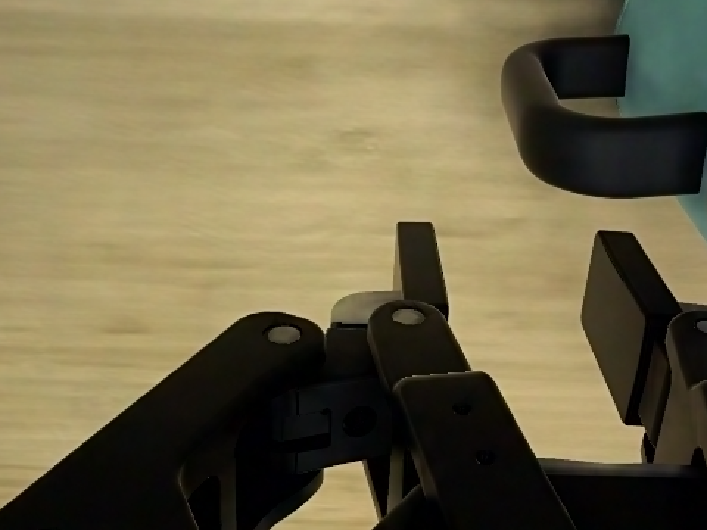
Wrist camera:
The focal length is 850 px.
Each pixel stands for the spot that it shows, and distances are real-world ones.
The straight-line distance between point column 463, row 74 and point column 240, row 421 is 19.5 centimeters.
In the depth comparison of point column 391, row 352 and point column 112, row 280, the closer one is point column 391, row 352.
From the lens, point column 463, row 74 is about 27.7 centimeters away.
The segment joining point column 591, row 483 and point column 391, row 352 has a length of 3.2 centimeters.
